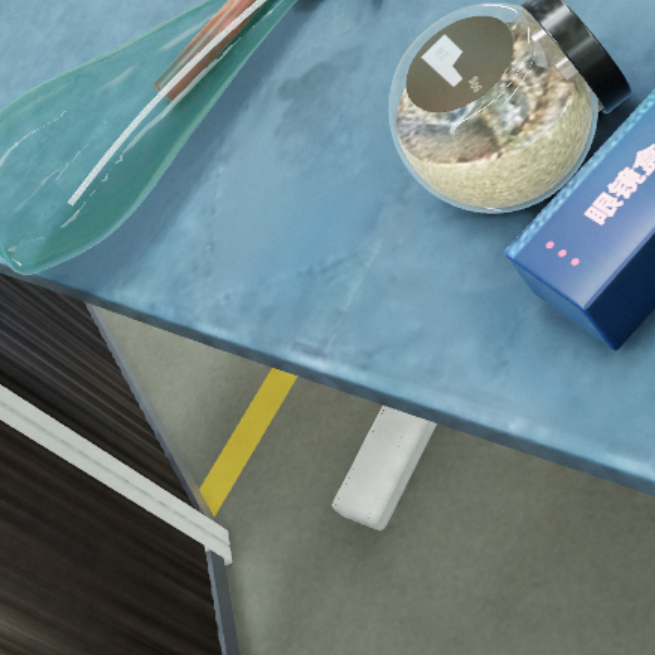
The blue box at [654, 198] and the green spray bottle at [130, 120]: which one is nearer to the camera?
The blue box.
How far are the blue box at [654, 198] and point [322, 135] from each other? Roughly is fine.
0.24 m.
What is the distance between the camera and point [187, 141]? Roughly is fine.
0.77 m.
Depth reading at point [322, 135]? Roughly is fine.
0.71 m.
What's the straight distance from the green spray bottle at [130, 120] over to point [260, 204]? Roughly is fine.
0.09 m.
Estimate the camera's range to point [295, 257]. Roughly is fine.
0.67 m.
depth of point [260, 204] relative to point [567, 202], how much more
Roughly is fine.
0.17 m.
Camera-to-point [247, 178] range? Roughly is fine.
0.72 m.
